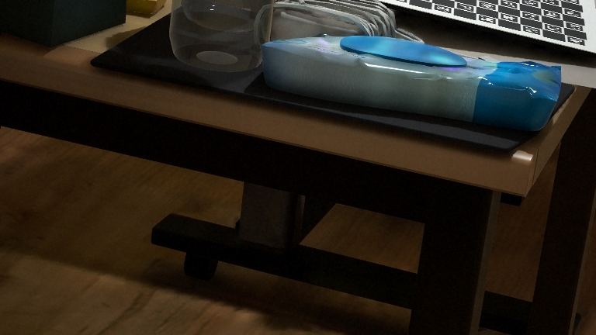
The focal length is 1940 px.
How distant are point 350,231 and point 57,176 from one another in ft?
1.698

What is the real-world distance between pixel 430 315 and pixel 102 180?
6.075ft

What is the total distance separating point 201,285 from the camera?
9.842 ft

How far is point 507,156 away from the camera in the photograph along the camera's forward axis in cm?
144.6

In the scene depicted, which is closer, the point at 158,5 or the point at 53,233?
the point at 158,5

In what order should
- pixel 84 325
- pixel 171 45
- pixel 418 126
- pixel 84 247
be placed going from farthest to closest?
1. pixel 84 247
2. pixel 84 325
3. pixel 171 45
4. pixel 418 126

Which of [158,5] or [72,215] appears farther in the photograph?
[72,215]

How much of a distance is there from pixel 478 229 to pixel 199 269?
1.496 m

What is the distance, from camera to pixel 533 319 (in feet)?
7.731

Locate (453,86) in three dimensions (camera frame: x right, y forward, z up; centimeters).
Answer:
(11.8, 147.6, 6.2)

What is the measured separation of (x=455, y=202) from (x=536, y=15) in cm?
27.3

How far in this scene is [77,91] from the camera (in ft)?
5.033

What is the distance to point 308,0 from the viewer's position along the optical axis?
1.603m

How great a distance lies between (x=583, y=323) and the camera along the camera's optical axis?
3042 millimetres

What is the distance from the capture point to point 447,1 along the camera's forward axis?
1713 mm

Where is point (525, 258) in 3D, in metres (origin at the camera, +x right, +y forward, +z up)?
(0.382, 3.263, -0.153)

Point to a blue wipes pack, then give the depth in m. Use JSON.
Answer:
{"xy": [306, 73], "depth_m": 1.487}

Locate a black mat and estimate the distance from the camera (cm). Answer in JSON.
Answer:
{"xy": [136, 50], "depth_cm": 155.0}

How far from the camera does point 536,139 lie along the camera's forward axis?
58.18 inches
